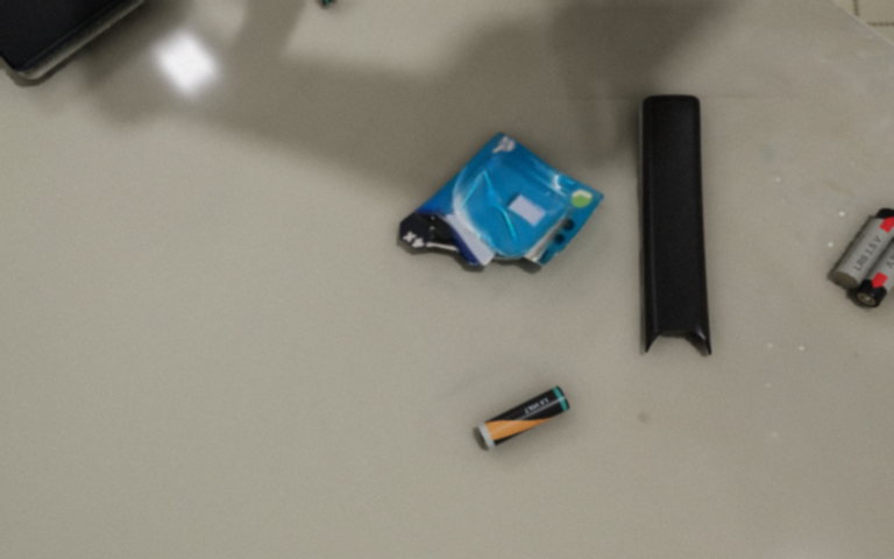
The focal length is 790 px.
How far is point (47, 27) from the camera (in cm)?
54.5
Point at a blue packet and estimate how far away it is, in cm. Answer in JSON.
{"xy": [511, 214], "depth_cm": 46.2}
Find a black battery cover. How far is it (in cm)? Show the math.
Position in the image: (673, 150)
Edges: (641, 226), (704, 223)
Span in pixels = sqrt((704 - 641)^2 + (226 - 223)^2) = 63 px
Physical span ≈ 3.5 cm
Distance = focal length * physical span / span in pixels = 790 * 3.5 / 63 = 43.9 cm
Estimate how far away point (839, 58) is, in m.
0.495
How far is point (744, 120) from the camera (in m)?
0.486
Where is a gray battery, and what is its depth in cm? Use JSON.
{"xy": [879, 290], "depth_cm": 42.1}
